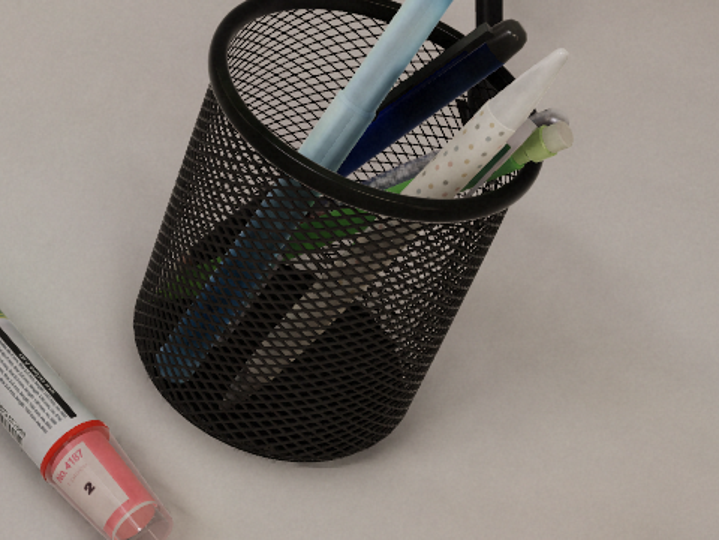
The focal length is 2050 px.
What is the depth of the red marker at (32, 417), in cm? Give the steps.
Physical size ≈ 1.9 cm
Opposite edges: (12, 435), (68, 388)
Size in the image = √((68 − 12)² + (435 − 388)²) = 73 px
Distance = focal length × physical size ÷ size in the image = 2050 × 1.9 ÷ 73 = 53.4 cm
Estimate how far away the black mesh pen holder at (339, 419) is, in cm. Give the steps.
Physical size ≈ 8.3 cm
Opposite edges: (185, 153), (460, 305)
Size in the image = √((460 − 185)² + (305 − 153)²) = 314 px
Distance = focal length × physical size ÷ size in the image = 2050 × 8.3 ÷ 314 = 54.2 cm
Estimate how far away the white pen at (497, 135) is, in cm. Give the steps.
Physical size ≈ 1.3 cm
Opposite edges: (475, 114), (514, 151)
Size in the image = √((514 − 475)² + (151 − 114)²) = 54 px
Distance = focal length × physical size ÷ size in the image = 2050 × 1.3 ÷ 54 = 49.4 cm
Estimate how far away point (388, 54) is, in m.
0.522
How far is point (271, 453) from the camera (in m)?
0.560
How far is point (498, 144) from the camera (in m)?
0.505
